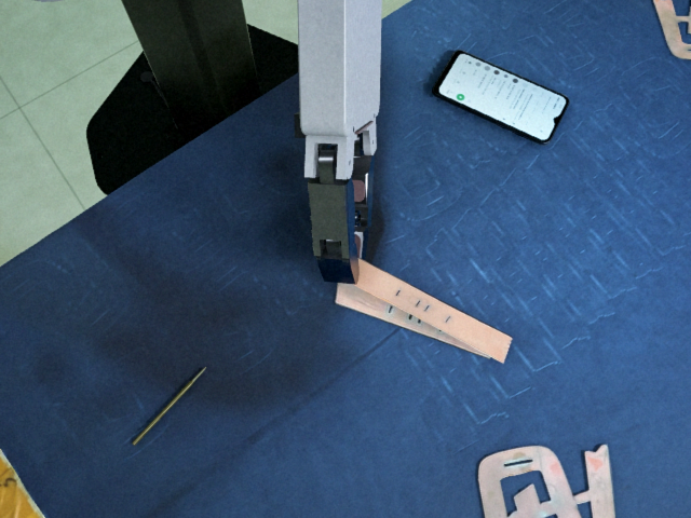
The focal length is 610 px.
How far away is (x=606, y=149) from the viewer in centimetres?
74.1

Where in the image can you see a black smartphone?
[462, 89]

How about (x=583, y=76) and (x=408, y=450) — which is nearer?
(x=408, y=450)

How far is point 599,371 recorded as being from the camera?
644 millimetres

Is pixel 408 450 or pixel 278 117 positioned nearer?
pixel 408 450

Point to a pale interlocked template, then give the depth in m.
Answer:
(495,504), 0.594 m

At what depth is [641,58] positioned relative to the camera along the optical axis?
31.12 inches

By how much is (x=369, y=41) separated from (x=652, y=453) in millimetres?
492

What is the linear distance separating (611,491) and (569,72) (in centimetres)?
50.1

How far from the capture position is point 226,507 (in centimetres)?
59.3

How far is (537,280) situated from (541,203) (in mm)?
96

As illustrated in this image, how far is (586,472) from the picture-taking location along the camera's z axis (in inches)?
23.83

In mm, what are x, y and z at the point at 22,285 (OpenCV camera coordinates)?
(-355, 29, 672)

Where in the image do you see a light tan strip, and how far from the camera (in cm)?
[486,340], 62.1 cm

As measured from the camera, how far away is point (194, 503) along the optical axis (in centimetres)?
59.4

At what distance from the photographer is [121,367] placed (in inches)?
25.23

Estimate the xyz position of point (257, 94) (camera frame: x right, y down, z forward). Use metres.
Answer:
(-0.181, -0.339, 1.258)

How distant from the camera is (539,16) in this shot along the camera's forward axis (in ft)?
2.669

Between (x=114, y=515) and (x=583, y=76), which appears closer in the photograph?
(x=114, y=515)

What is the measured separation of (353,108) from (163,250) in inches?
11.63
